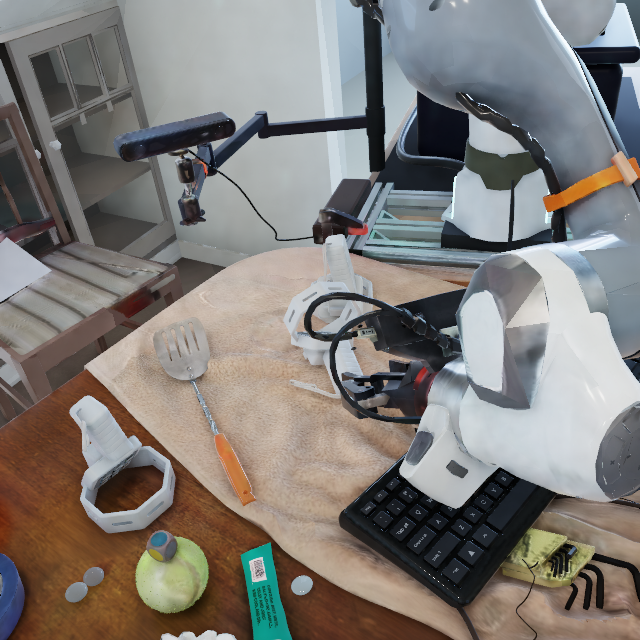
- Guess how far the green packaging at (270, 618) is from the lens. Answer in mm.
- ~545 mm
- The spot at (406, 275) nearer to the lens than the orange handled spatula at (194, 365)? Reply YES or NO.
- NO
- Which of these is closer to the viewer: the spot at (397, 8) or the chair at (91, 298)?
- the spot at (397, 8)
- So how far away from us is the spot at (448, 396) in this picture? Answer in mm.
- ~514 mm
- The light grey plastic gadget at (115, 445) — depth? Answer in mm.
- ~645 mm
